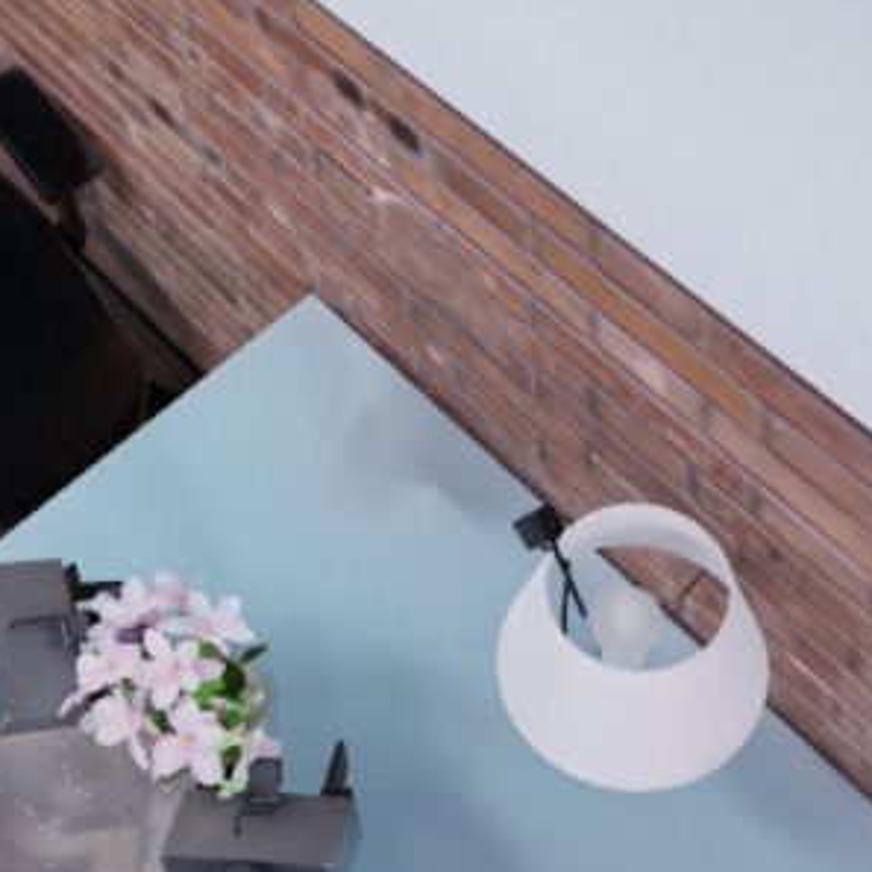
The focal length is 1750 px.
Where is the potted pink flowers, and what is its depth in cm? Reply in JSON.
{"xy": [206, 720], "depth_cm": 148.3}
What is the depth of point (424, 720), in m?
1.683
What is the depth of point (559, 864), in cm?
159.3
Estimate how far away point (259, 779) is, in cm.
149.8
